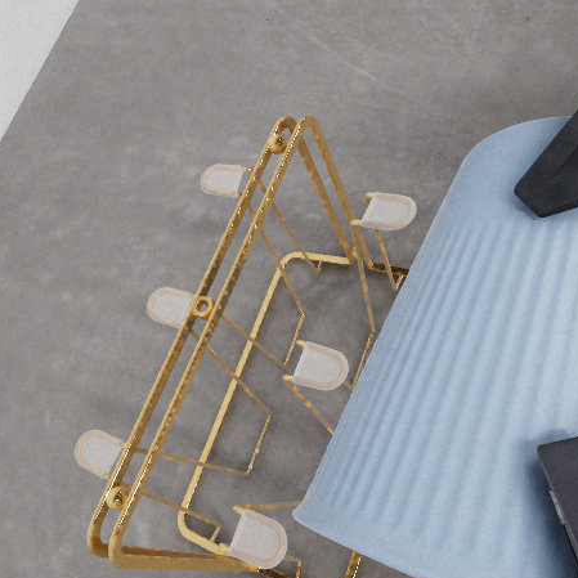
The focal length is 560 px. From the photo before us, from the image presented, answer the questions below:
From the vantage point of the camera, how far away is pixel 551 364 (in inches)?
4.19

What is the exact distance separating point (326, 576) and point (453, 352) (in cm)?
28.7

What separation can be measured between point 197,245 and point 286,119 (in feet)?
0.727

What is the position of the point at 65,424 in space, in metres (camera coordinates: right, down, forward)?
(-0.189, 0.114, 0.447)

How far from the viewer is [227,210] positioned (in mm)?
494

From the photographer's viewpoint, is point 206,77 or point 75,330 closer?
point 75,330

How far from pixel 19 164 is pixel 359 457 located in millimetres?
609

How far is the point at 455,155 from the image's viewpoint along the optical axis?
45.2 centimetres

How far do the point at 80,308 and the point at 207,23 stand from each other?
1.111 feet

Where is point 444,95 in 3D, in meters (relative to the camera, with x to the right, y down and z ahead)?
(0.126, -0.158, 0.479)

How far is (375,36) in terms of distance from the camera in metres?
0.530

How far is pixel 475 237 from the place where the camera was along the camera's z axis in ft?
0.424

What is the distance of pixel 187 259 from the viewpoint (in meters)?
0.483

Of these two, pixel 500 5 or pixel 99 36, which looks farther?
pixel 99 36

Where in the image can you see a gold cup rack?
[255, 545]

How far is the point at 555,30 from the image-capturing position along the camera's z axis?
1.559 feet

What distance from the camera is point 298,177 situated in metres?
0.487

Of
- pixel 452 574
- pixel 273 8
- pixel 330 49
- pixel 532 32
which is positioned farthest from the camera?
pixel 273 8
